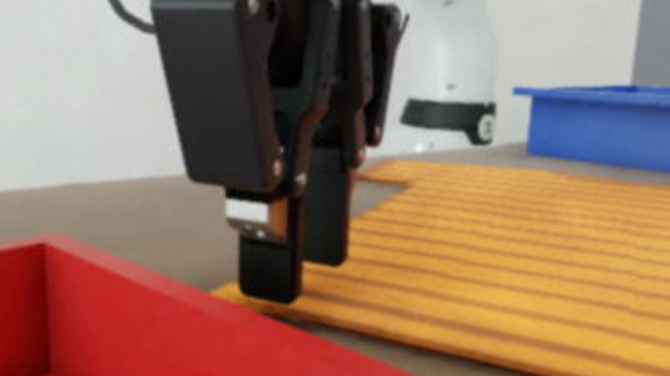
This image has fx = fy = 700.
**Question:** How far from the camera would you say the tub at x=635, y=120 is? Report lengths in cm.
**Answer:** roughly 66.6 cm

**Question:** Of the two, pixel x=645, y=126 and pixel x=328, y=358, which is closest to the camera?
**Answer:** pixel x=328, y=358

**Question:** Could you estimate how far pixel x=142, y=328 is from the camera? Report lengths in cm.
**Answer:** roughly 16.0 cm

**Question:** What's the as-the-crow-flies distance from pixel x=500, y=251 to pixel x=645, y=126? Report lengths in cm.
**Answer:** roughly 38.6 cm

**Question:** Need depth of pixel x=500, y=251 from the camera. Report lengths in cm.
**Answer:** roughly 34.4 cm

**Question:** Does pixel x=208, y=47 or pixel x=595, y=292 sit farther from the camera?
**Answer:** pixel x=595, y=292

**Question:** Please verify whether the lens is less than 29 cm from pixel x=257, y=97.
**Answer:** yes

